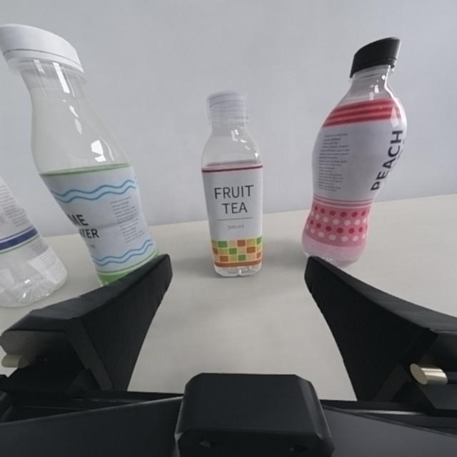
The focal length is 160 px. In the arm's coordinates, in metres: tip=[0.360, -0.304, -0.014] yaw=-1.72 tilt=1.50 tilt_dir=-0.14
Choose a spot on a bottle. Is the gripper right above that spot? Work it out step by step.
Bottle: pixel (103, 180)
Going straight down, the gripper lands at: (241, 326)
Offset right in the picture ~ -0.107 m
Offset up in the picture ~ 0.039 m
Picture right, in the arm's axes = (cos(yaw), sin(yaw)) = (cos(-1.72), sin(-1.72)) = (-0.149, -0.989)
Picture up, in the arm's axes = (-sin(yaw), cos(yaw)) = (0.989, -0.149)
Move = offset right * picture right + offset up * picture up = -0.107 * (-0.149, -0.989) + 0.039 * (0.989, -0.149) = (0.055, 0.100) m
Target = tip + move = (0.360, -0.304) + (0.055, 0.100) = (0.415, -0.204) m
Length of the move = sqrt(0.055**2 + 0.100**2) = 0.114 m
Lined up (within 0.02 m)? 0.114 >= 0.02, so no
